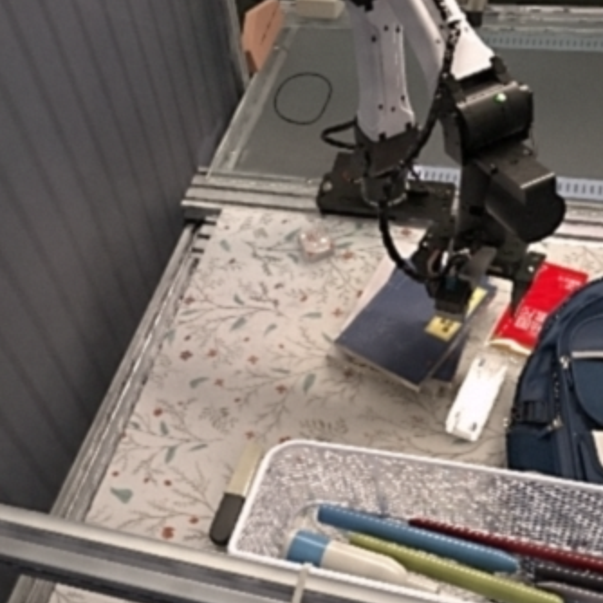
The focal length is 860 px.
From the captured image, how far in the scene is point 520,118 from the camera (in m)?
0.872

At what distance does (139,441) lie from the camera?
1.066 meters

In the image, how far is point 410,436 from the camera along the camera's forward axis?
1.030 meters

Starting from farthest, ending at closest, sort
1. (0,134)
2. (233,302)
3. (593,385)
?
(233,302), (593,385), (0,134)

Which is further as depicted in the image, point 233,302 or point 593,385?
point 233,302

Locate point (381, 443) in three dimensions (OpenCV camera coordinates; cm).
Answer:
(9.6, 17.0, 102.8)

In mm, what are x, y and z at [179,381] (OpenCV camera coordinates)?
(-161, 106, 1119)

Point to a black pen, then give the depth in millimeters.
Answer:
(560, 573), 535 millimeters

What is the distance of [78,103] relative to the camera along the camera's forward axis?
100.0cm

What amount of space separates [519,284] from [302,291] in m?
0.336

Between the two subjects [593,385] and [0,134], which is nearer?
[0,134]

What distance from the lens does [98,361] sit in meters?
1.144

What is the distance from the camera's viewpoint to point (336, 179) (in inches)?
51.46

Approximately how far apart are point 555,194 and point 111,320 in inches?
24.03

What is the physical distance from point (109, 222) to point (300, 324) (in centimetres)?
28.8

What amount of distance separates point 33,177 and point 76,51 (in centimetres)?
16.5

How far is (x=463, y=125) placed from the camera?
2.834ft

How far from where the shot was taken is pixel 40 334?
98.8 centimetres

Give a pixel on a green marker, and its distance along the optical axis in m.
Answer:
(450, 571), 0.538 m
